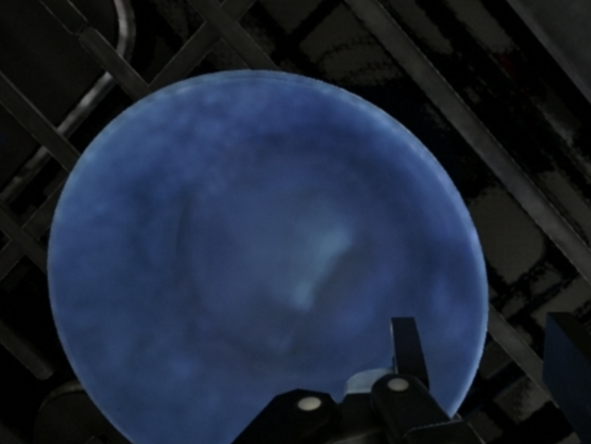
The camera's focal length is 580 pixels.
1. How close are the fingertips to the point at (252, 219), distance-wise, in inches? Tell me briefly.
Approximately 5.7 inches.
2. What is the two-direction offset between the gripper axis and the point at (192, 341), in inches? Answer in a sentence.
In the gripper's frame, pointing the fingers straight at the point at (192, 341) calls for a shift of 4.6 inches to the left and 1.9 inches down.
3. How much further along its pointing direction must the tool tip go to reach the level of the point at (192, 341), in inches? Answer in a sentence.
The point at (192, 341) is 4.3 inches ahead.
